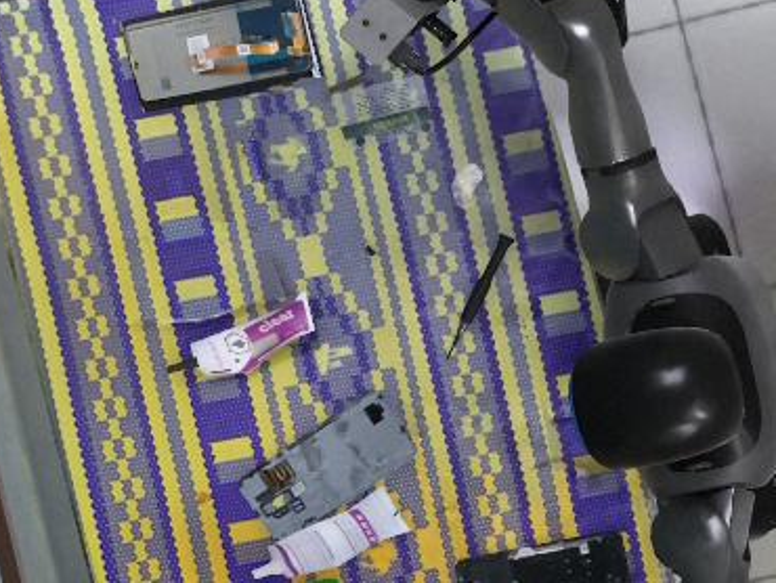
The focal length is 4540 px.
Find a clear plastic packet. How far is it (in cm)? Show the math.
Position in the image: (399, 110)
Edge pixels: (339, 122), (427, 102)
Apparent span = sqrt((427 - 339)**2 + (122 - 102)**2) = 90 px
True span ~ 8.5 cm
Depth = focal length * true span / apparent span = 4540 * 8.5 / 90 = 428.8 cm
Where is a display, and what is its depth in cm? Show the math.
Position in the image: (227, 40)
Edge pixels: (132, 70), (301, 33)
Apparent span = sqrt((301 - 132)**2 + (70 - 33)**2) = 173 px
True span ~ 16.5 cm
Depth = focal length * true span / apparent span = 4540 * 16.5 / 173 = 433.0 cm
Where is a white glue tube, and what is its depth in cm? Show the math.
Position in the image: (313, 550)
Edge pixels: (283, 567), (395, 508)
Apparent span = sqrt((395 - 283)**2 + (567 - 508)**2) = 127 px
True span ~ 11.9 cm
Depth = focal length * true span / apparent span = 4540 * 11.9 / 127 = 425.4 cm
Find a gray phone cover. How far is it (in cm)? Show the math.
Position in the image: (349, 458)
Edge pixels: (257, 515), (398, 418)
Apparent span = sqrt((398 - 257)**2 + (515 - 418)**2) = 171 px
True span ~ 16.1 cm
Depth = focal length * true span / apparent span = 4540 * 16.1 / 171 = 427.5 cm
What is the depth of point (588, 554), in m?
4.247
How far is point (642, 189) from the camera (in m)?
3.938
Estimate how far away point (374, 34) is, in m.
4.120
